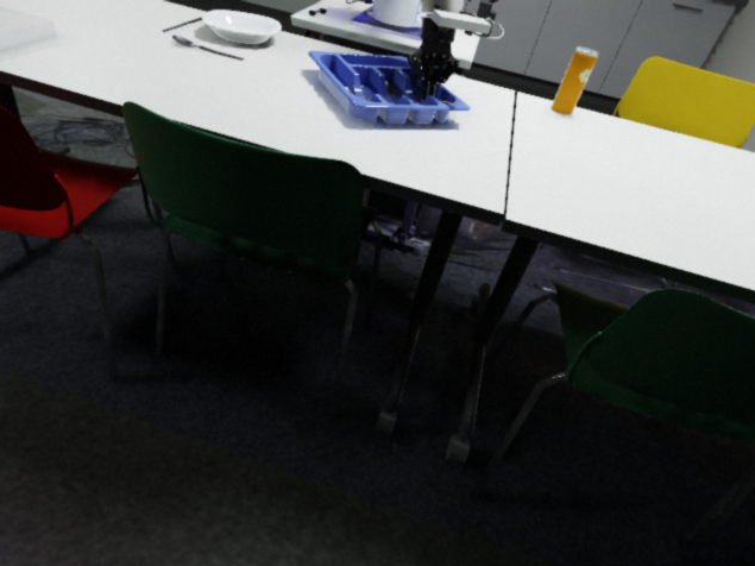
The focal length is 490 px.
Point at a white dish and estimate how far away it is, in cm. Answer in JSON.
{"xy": [237, 23], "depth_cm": 141.9}
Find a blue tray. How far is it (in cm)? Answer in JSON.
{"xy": [358, 74], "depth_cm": 114.7}
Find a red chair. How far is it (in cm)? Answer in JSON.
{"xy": [21, 177], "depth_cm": 92.9}
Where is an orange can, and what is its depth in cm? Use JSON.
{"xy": [578, 77], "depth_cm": 123.9}
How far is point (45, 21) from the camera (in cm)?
110.9
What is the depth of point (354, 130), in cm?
101.2
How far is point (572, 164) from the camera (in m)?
1.060
